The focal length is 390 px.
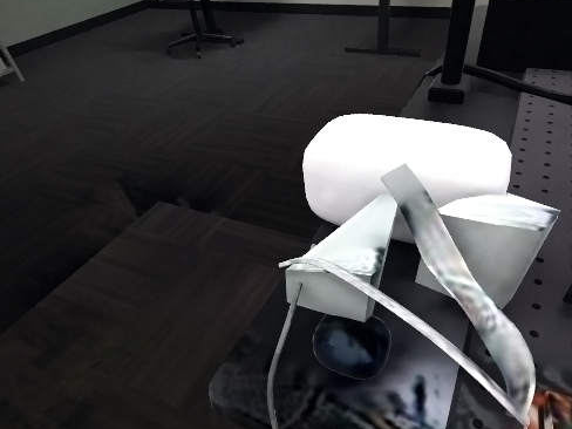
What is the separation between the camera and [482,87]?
0.58 m

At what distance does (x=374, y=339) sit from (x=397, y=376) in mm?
40

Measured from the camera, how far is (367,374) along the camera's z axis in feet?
0.73

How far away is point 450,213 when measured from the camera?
21.3 cm

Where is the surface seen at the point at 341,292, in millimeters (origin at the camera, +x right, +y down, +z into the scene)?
(34, 47, 225)

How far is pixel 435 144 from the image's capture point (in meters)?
0.30

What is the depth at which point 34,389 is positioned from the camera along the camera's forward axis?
1.23 metres

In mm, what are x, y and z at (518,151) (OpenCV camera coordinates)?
(256, -67, 413)

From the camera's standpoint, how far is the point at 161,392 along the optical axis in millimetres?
1156

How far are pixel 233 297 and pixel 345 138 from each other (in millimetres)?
1180

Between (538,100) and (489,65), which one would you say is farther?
(489,65)

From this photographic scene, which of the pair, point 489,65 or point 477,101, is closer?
point 477,101

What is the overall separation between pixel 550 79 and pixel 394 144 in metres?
0.41

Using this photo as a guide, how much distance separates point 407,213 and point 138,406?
1.19m

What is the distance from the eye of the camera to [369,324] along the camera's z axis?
0.23m

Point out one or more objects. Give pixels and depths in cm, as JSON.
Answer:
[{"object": "white rounded cylinder", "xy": [435, 170], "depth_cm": 27.9}]

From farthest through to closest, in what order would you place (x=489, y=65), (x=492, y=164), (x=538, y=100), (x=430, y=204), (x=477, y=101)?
(x=489, y=65) > (x=477, y=101) > (x=538, y=100) > (x=492, y=164) > (x=430, y=204)

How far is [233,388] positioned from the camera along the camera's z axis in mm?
251
